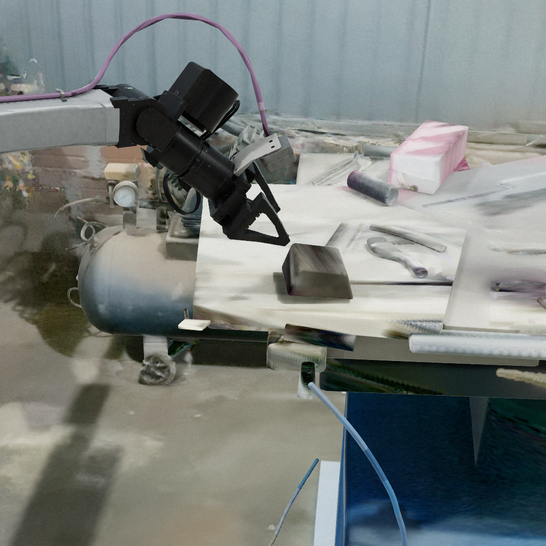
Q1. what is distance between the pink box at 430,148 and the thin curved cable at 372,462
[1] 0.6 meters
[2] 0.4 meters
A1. 1

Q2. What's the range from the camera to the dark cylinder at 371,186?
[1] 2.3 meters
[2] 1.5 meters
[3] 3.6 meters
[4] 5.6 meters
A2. 2

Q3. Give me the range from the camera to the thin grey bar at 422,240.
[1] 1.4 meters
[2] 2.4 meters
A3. 1

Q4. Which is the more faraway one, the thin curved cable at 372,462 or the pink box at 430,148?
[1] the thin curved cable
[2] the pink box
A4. 2

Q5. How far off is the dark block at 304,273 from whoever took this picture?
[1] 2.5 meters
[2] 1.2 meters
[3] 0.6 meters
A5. 2

